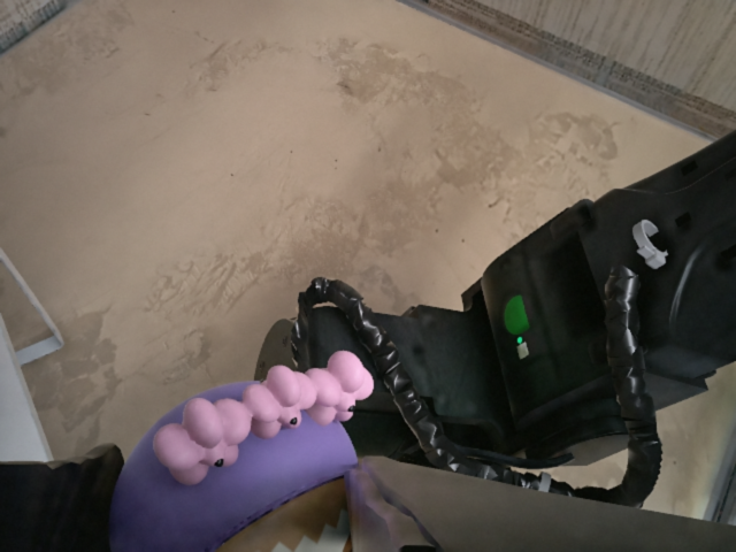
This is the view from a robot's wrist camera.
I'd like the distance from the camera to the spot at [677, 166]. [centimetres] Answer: 22.8cm
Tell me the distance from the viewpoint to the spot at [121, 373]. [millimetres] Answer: 484mm
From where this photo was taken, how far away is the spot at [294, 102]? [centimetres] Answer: 63.3cm
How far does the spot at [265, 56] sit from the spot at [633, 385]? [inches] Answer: 21.3in
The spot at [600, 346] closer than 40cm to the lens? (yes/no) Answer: yes
